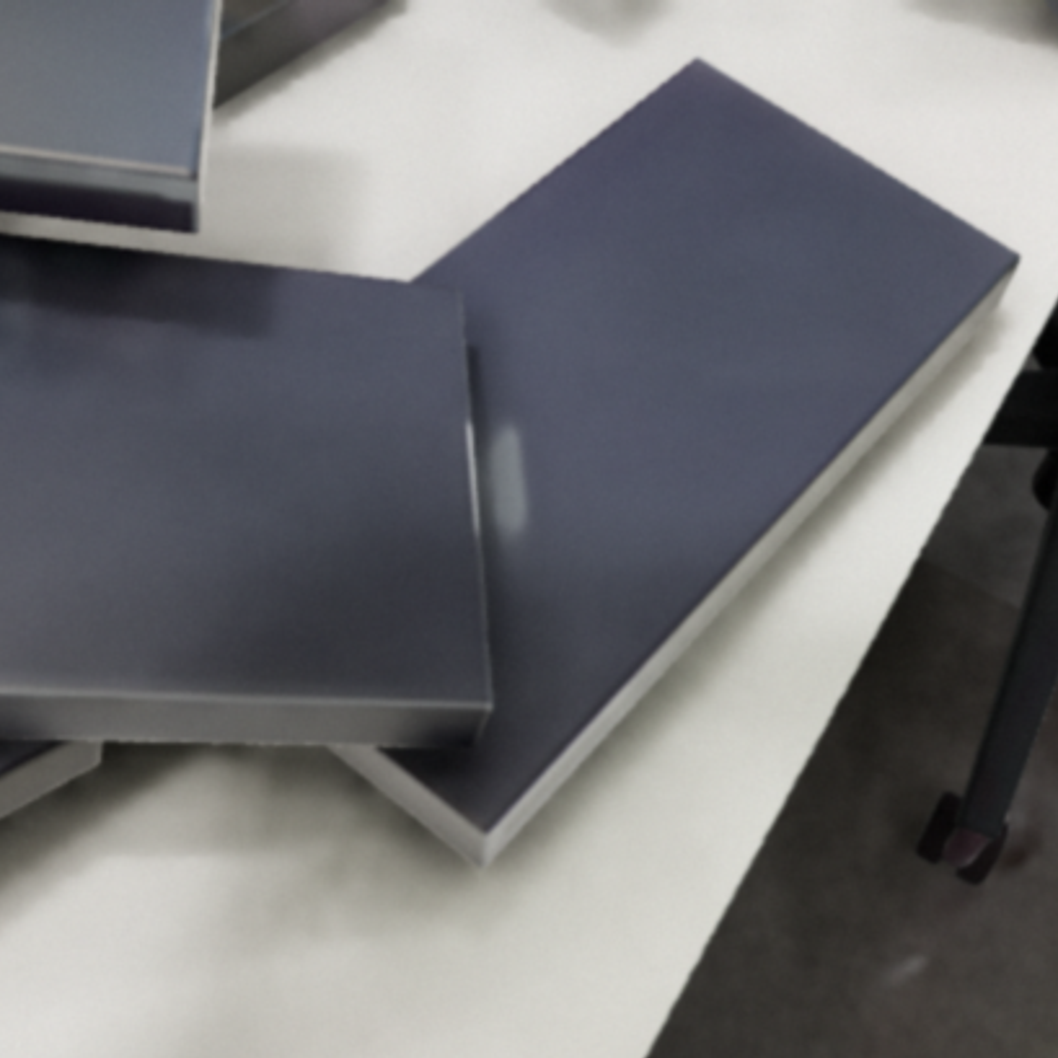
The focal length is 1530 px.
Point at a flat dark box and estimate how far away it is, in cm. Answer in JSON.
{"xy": [684, 311], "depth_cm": 32.9}
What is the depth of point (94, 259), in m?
0.279
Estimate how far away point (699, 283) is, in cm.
33.4
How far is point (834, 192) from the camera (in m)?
0.354
